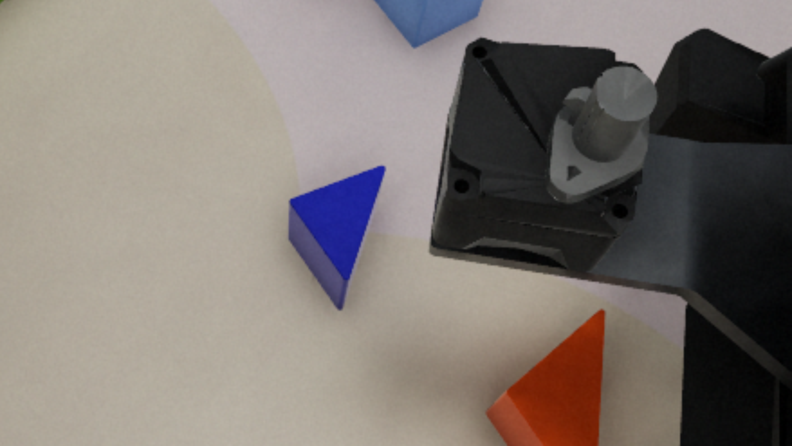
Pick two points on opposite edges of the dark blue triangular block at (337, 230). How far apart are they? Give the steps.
Actual size ~ 2.4 cm
Edge pixels: (288, 214), (365, 239)
Size in the image = sqrt((365 - 288)**2 + (239 - 214)**2) = 81 px
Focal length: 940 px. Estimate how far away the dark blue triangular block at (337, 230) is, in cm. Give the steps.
Depth = focal length * actual size / size in the image = 940 * 2.4 / 81 = 27.9 cm
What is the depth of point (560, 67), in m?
0.13
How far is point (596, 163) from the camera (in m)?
0.12
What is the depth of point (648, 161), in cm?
14.7
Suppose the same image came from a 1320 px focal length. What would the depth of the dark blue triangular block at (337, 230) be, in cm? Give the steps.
Depth = focal length * actual size / size in the image = 1320 * 2.4 / 81 = 39.1 cm
